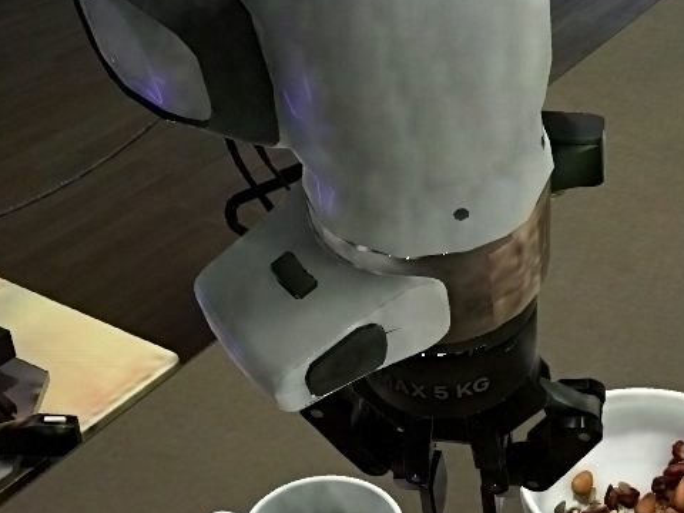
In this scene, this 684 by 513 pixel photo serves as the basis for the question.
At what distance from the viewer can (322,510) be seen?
68.4 centimetres

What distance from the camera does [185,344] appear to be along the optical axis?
8.212ft

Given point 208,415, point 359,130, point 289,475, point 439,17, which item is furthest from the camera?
point 208,415

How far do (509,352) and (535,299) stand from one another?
2.3cm

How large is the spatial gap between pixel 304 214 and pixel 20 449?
1.870 ft

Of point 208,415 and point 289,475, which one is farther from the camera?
point 208,415

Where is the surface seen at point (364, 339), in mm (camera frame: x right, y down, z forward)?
(8, 28, 387)

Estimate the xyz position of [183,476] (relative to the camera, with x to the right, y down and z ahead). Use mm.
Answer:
(-107, 150, 798)

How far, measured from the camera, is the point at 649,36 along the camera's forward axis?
145.8 centimetres

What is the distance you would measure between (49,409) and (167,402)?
157 millimetres

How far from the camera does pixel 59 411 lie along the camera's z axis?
0.976 metres

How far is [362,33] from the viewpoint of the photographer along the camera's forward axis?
1.038ft

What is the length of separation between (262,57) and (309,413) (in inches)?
7.99

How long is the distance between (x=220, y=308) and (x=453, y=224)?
0.092 m

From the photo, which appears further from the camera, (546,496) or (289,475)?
(289,475)

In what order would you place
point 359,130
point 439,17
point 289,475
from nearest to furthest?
point 439,17 < point 359,130 < point 289,475

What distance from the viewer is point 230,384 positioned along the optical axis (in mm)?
883

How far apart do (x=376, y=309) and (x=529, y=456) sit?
0.568 feet

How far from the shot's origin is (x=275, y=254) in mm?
409

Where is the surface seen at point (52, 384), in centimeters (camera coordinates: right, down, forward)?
(-24.3, 10.8, 100.9)

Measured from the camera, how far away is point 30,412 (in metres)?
0.962

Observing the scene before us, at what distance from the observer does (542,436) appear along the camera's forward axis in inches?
20.25
